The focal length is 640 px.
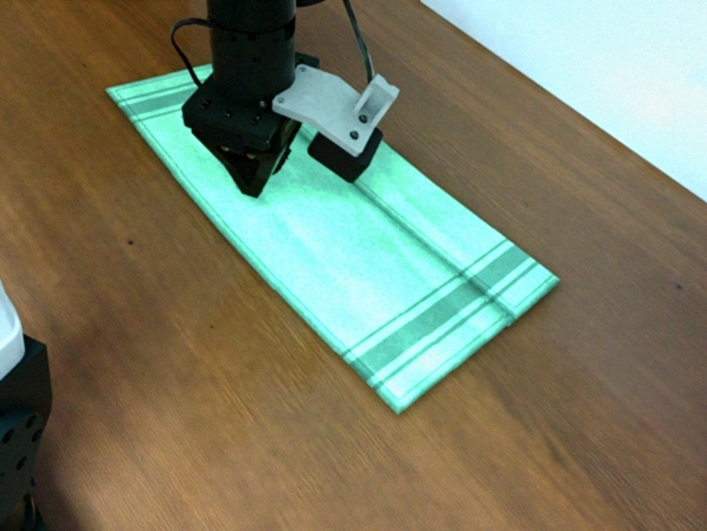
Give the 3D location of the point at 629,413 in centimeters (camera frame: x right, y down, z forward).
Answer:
(22.9, 12.3, 52.8)

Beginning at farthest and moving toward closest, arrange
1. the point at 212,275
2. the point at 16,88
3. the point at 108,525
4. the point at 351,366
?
the point at 16,88 → the point at 212,275 → the point at 351,366 → the point at 108,525

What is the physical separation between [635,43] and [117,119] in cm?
58.7

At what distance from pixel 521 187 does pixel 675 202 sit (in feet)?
0.624

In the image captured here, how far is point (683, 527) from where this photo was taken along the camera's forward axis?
469 mm

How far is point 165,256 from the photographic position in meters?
0.549

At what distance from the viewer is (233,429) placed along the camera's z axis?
456 mm

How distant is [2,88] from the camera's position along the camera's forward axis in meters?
0.655

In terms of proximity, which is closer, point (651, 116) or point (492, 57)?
point (651, 116)

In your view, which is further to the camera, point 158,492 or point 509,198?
point 509,198

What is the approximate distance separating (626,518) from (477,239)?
27.3cm

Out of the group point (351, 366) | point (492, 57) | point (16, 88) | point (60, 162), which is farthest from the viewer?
point (492, 57)

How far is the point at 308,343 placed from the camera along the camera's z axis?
51.6 cm

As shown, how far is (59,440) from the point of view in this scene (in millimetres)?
428

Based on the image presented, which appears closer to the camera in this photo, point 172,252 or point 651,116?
point 172,252

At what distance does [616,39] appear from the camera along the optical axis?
754 mm

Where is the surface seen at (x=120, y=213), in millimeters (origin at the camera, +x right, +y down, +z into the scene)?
(-210, -47, 571)

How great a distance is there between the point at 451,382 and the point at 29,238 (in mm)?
372

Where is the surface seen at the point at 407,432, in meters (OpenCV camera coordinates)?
(0.041, 0.126, 0.479)

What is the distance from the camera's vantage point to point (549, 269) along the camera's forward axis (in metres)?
0.624

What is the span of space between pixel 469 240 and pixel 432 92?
26.2 cm

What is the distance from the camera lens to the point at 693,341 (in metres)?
0.596

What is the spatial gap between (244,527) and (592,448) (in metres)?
0.274
